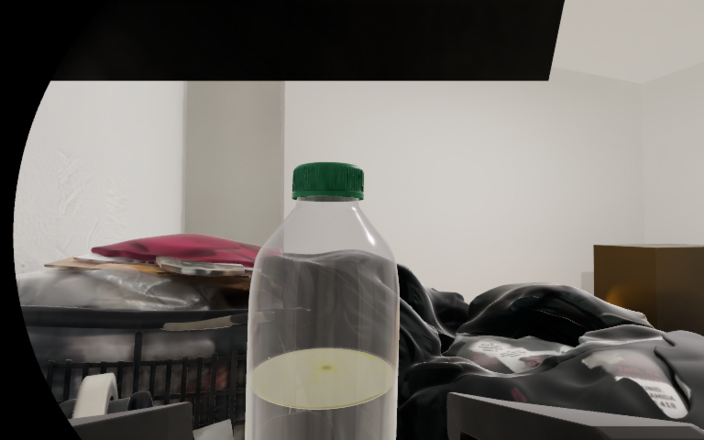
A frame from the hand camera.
does the dark grey plastic basket at pixel x=223, y=428 fall within 50 centimeters of gripper tips
yes
Looking at the fingertips, which is closer: the maroon cloth at pixel x=208, y=245 or the clear bottle at pixel x=346, y=262? Reply in plain English.
That would be the clear bottle.
Hey, is point x=126, y=390 within 48 centimeters of your fingertips right now?
yes
Which way should I jog the tool to line it up with point x=651, y=368, left or right? Reply in plain English.
For point x=651, y=368, it's right.
Before grasping point x=58, y=333, should you move the gripper right?
no
How much further along its pointing direction must the tool tip go to reach the level of point x=651, y=368? Reply in plain English.
Around 16.2 centimeters forward.
Tell me how much farther the gripper must advance to line up with point x=58, y=333. Reply in plain English.
About 21.6 centimeters.
